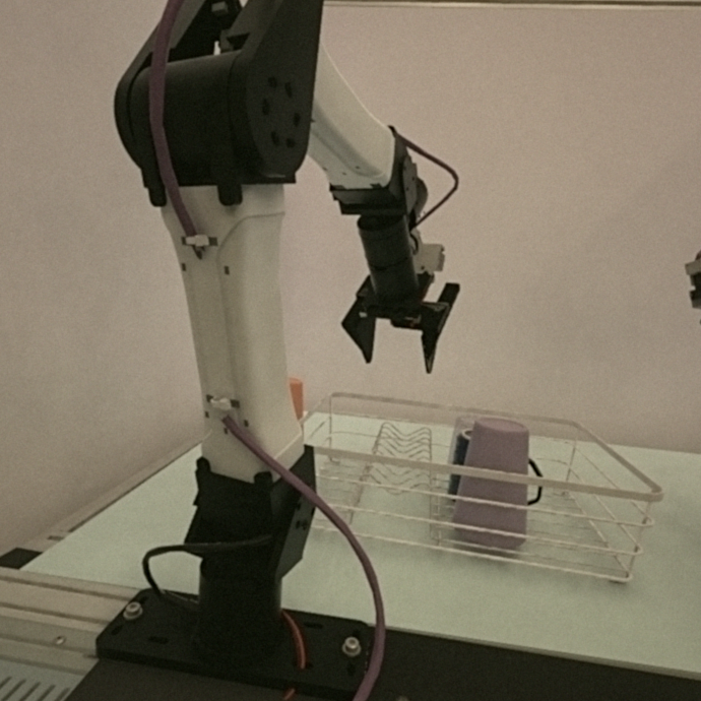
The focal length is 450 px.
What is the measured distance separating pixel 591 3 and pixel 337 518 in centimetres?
122.9

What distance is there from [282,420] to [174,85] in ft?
0.691

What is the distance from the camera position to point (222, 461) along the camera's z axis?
0.319 meters

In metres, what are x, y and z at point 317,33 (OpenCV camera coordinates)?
(-0.019, -0.188, 0.271)

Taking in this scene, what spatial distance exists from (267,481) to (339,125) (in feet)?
0.890

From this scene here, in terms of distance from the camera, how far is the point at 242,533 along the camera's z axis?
0.335m

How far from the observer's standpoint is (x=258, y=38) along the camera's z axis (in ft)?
0.745

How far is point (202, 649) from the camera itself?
31.7 cm

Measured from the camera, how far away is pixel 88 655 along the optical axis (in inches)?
13.32

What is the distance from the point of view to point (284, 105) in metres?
0.249

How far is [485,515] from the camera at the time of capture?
1.645ft

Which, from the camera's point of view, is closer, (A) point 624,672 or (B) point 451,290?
(A) point 624,672

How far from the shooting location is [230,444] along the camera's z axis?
310 millimetres

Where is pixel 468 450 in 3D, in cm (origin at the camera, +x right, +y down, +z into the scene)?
(14.0, 11.8, 53.1)

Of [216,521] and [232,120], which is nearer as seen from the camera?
[232,120]

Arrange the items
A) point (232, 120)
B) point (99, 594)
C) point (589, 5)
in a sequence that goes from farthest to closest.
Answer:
point (589, 5)
point (99, 594)
point (232, 120)

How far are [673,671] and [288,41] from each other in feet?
1.770
